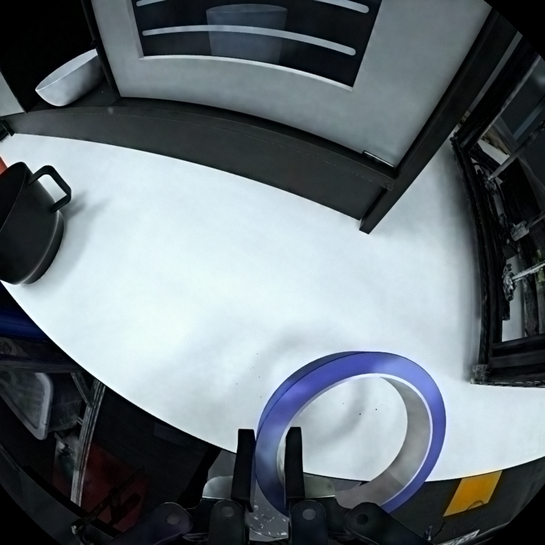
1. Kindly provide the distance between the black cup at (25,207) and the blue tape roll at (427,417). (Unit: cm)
Straight line: 34.2 cm.
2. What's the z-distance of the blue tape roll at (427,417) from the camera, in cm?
About 8.6 cm from the camera.
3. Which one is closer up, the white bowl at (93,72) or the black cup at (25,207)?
That's the black cup.
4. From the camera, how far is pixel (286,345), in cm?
18.6 cm from the camera.
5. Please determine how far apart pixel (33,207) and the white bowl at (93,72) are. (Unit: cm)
About 19.8 cm, straight-line.
